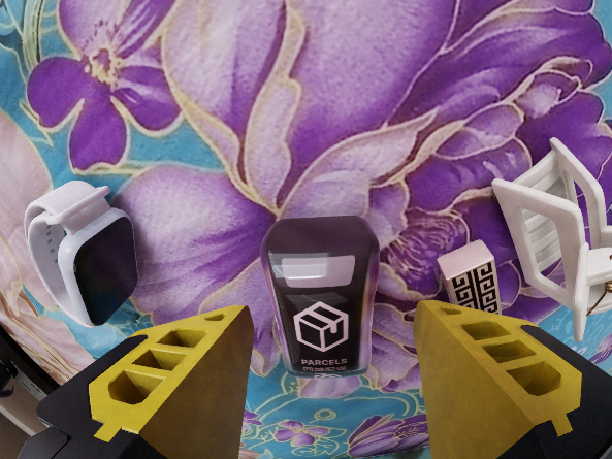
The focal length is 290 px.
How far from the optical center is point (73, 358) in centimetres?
15.2

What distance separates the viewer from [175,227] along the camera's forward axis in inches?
3.68

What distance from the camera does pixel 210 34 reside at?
2.45 inches

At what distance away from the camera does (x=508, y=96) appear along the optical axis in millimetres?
67

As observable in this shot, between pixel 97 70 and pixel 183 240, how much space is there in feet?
0.213

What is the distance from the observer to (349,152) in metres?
0.080

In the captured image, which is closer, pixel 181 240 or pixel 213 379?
pixel 213 379

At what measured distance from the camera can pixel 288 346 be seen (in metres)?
0.080

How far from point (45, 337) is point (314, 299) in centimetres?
21.7

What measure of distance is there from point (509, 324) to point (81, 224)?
12.5cm

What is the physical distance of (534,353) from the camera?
0.152ft

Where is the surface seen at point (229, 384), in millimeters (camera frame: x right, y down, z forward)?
(-21, 43, 72)

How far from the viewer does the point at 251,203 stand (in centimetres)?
9.1

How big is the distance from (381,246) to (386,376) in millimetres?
81

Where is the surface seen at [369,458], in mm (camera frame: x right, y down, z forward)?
(54, 196, 193)

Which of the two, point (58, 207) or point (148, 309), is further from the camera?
point (148, 309)

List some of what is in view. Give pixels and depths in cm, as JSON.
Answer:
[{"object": "black toy car", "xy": [323, 343], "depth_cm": 7.7}]
